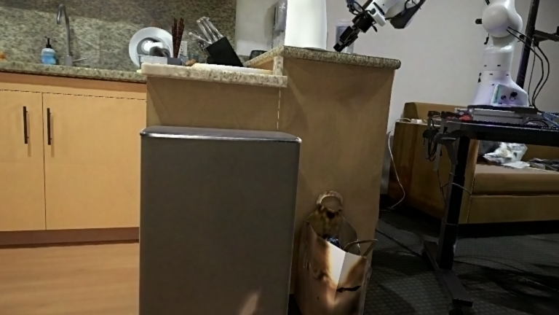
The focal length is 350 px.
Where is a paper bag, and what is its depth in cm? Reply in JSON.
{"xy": [325, 289], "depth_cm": 117.7}
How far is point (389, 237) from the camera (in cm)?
216.0
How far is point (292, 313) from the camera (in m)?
1.30
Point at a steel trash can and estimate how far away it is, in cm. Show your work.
Location: (243, 243)
Endpoints: (139, 220), (294, 220)
Size in pixels = 294 - 139 = 155 px
Actual size ~ 45.2 cm
Distance from the camera = focal length * actual size / size in pixels = 350 * 45.2 / 155 = 102.1 cm
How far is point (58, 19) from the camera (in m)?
1.79
